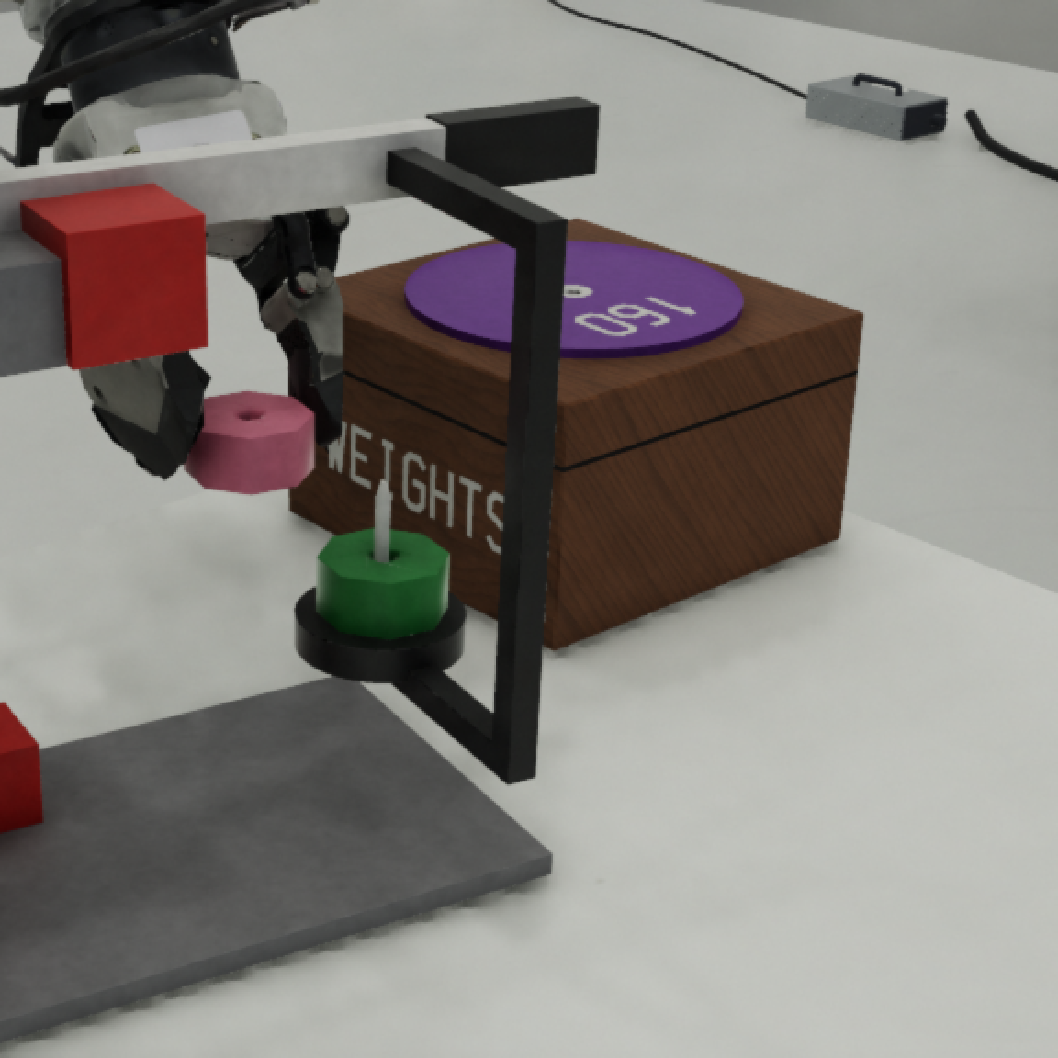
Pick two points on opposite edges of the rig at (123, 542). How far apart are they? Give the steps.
Actual size ≈ 24.8 cm
Opposite edges: (123, 154), (123, 1004)
Size in pixels = 1004 - 154 = 850 px
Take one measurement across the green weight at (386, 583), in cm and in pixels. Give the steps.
Actual size ≈ 4.2 cm
Opposite edges: (315, 583), (447, 583)
Size in pixels = 447 - 315 = 132 px
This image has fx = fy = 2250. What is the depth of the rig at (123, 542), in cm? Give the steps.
Distance = focal length × actual size / size in pixels = 2250 × 24.8 / 850 = 65.6 cm
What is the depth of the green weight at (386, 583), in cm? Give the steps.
Distance = focal length × actual size / size in pixels = 2250 × 4.2 / 132 = 71.6 cm
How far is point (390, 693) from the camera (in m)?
0.85
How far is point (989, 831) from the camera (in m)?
0.76
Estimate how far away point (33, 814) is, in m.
0.74
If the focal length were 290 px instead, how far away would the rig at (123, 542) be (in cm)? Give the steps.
Distance = focal length × actual size / size in pixels = 290 × 24.8 / 850 = 8.5 cm
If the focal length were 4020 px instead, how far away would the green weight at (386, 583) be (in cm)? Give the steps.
Distance = focal length × actual size / size in pixels = 4020 × 4.2 / 132 = 127.9 cm
